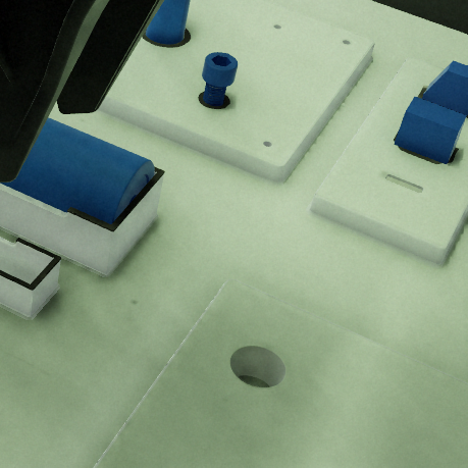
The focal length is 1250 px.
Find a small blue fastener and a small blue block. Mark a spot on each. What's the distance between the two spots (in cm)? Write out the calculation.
Small blue fastener: pixel (215, 62), depth ≈ 48.9 cm
Small blue block: pixel (426, 118), depth ≈ 47.2 cm
Gap across the image ≈ 8.1 cm
Depth gap = 48.9 - 47.2 = 1.7 cm
Distance = √(gap across the image² + depth gap²) = √(8.1² + 1.7²) = 8.3 cm
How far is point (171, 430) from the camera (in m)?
0.355
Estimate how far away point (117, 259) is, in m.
0.427
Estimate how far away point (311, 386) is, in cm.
37.4
